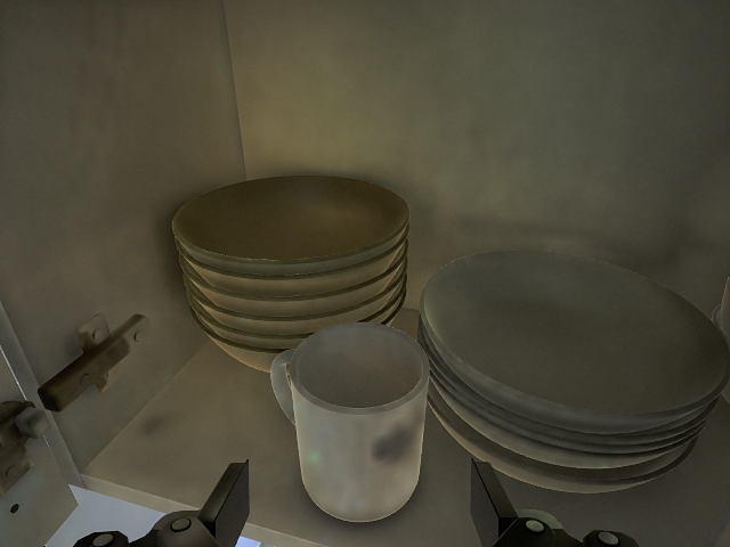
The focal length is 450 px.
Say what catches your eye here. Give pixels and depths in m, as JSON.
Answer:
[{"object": "white cup", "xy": [364, 437], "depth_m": 0.248}, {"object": "round shallow dish", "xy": [542, 320], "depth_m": 0.384}, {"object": "beige bowl", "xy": [233, 229], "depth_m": 0.424}]

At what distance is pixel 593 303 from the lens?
383 millimetres

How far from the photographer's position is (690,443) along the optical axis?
0.927 ft

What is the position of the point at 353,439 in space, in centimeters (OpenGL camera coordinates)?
(-0.7, -9.1, -24.9)

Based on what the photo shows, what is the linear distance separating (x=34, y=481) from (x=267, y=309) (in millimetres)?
176

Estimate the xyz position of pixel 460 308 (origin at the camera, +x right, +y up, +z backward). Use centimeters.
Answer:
(7.9, -2.9, -37.8)

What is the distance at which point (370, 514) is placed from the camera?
0.926 feet

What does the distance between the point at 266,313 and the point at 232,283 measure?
32 millimetres

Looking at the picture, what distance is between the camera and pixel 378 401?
1.112 ft

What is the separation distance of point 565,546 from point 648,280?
0.963ft

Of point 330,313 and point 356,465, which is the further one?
point 330,313

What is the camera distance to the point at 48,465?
29.1 centimetres

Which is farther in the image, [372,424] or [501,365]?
[501,365]

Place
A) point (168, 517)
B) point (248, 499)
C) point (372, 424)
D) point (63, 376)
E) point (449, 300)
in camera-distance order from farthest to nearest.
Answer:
point (449, 300), point (63, 376), point (372, 424), point (248, 499), point (168, 517)

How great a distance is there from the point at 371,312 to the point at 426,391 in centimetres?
10.0

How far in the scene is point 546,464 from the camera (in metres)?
0.320

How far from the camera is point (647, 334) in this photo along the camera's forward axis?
13.60 inches

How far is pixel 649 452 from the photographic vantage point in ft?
0.819
